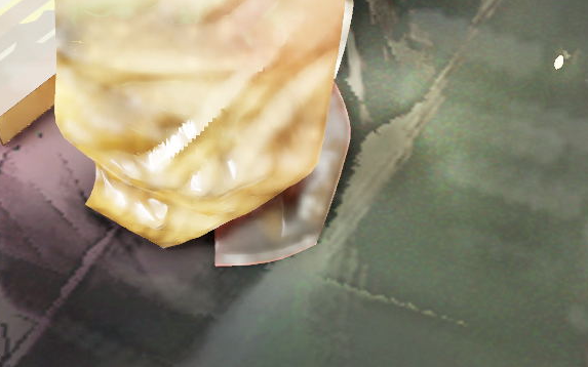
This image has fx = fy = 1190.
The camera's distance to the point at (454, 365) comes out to 51 cm.
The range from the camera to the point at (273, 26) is 50 cm.
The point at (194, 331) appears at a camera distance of 52 cm.
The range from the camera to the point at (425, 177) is 57 cm.
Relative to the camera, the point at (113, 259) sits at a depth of 54 cm.
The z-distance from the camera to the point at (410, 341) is 52 cm.
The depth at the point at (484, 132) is 59 cm.
